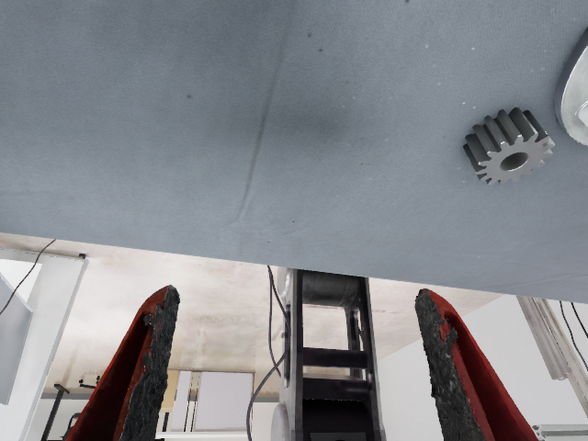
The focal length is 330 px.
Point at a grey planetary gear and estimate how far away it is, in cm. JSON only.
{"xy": [503, 138], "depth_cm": 19.0}
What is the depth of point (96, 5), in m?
0.15
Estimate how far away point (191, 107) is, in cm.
19.2
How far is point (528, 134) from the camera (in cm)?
18.6
